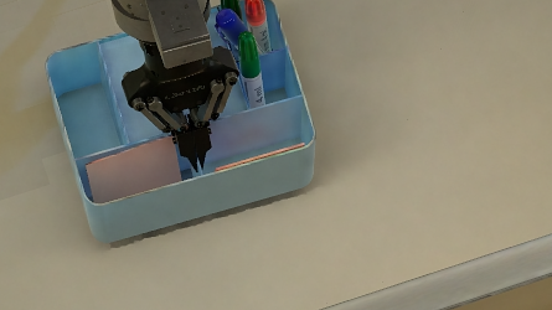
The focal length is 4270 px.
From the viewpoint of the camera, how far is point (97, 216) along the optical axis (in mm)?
3508

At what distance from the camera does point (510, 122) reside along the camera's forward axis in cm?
363.8

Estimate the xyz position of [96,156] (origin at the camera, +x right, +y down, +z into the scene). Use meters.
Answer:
(-0.147, 0.002, 3.500)

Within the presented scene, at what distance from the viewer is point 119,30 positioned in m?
3.67

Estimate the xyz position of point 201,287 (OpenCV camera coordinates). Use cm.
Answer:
(-6.3, 11.1, 359.2)

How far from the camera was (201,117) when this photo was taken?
135.97 inches

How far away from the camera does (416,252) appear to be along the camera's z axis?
11.813 ft

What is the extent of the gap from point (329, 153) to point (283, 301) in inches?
5.44

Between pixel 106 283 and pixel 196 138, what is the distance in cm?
18.6

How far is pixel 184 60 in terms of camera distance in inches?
129.83

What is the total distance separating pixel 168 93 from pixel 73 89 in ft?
0.68

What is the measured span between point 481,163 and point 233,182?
0.768 ft

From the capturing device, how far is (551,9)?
12.047 ft

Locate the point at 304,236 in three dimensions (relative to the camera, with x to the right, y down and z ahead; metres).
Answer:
(0.024, 0.069, 3.606)

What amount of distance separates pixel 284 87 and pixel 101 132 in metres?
0.16

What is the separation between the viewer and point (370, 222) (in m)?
3.61

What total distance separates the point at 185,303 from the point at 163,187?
0.468 feet

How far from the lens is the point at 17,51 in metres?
3.66
